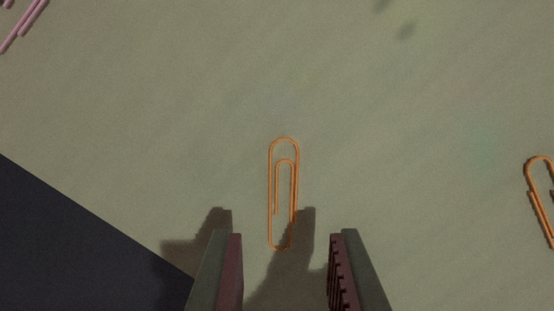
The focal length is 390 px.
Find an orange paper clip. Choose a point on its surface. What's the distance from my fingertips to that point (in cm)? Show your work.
Where the fingertips would meet: pixel (285, 265), depth ≈ 10.4 cm
Orange paper clip: pixel (275, 168), depth ≈ 13.5 cm
Forward = object depth − fingertip depth = 13.5 − 10.4 = 3.1 cm
Right of the fingertips ≈ -0.3 cm
Down from the fingertips ≈ -2.4 cm
Total distance = √(forward² + right² + down²) = √(3.1² + (-0.3)² + (-2.4)²) = 3.9 cm
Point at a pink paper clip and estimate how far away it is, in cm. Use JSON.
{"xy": [21, 32], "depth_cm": 11.6}
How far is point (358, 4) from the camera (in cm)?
11.5
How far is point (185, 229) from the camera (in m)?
0.149
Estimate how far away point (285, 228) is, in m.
0.148
